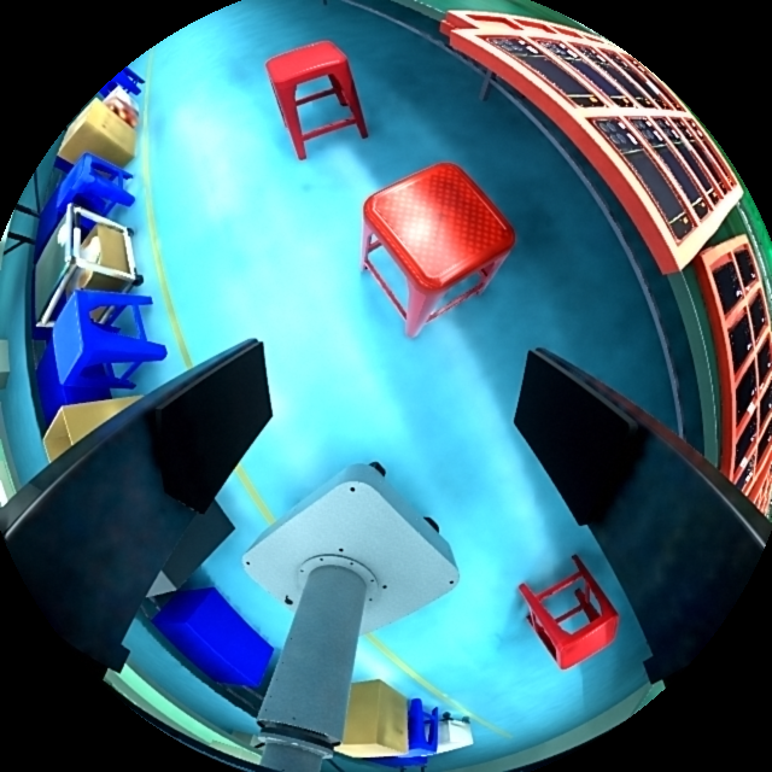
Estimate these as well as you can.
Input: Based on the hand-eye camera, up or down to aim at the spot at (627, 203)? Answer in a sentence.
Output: Move up in the image.
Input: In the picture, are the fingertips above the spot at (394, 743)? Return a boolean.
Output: True.
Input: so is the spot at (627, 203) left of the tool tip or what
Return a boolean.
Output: False
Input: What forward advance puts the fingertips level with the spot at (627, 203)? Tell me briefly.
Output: Around 148 millimetres to go.
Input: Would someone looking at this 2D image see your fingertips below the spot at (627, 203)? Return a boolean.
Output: True.
